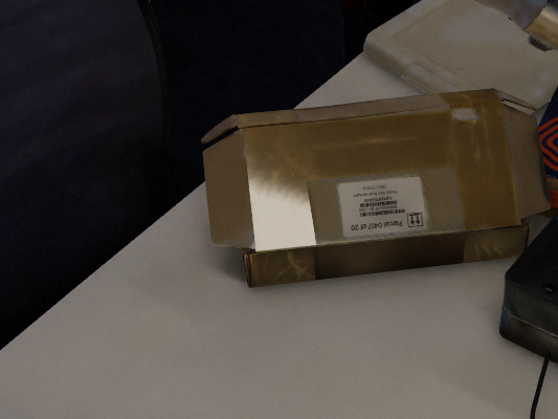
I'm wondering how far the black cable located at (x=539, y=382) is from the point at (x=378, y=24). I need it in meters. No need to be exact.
The distance is about 0.7 m.
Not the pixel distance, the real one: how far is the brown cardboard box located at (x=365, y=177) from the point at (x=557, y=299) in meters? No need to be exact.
Best guess: 0.2 m.
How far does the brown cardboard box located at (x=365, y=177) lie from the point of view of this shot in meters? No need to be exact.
The depth is 1.5 m.
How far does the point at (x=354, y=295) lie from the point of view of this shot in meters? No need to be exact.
1.5 m, roughly.
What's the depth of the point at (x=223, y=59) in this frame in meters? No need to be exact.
That's 3.0 m.
